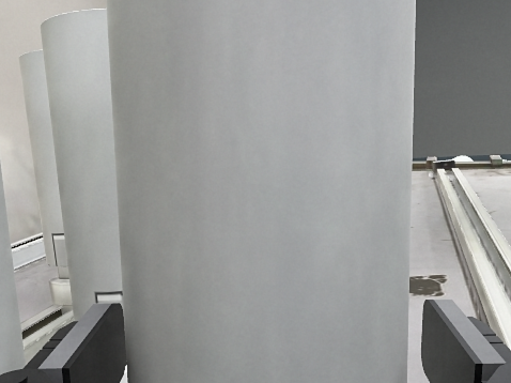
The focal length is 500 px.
The distance separating pixel (65, 119) from the fingertips is 16.1 cm.
Along the gripper's pointing direction, pixel (93, 224) lies ahead of the fingertips by 10.1 cm.
Relative to the jaws and in their own frame, pixel (59, 47) is 10.4 cm left, 8.9 cm up and 11.5 cm forward.
In the wrist camera view, aligning the jaws with pixel (93, 224) takes a move of 8.9 cm left and 0.4 cm up.
